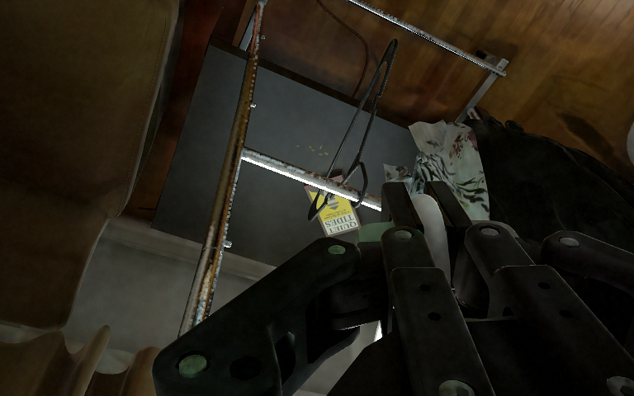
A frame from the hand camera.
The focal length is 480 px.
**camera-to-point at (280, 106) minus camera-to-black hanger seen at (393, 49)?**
30.8 centimetres

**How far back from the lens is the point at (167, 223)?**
131.8 centimetres

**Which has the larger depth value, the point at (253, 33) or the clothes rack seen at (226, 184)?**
the point at (253, 33)

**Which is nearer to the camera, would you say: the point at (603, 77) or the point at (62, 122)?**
the point at (62, 122)

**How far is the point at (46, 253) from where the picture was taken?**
112.1 centimetres

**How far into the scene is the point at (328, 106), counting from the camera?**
112.2 centimetres

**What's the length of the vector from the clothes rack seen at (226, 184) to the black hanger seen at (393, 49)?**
39.6 centimetres

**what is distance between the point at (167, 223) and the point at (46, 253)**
30.5 centimetres

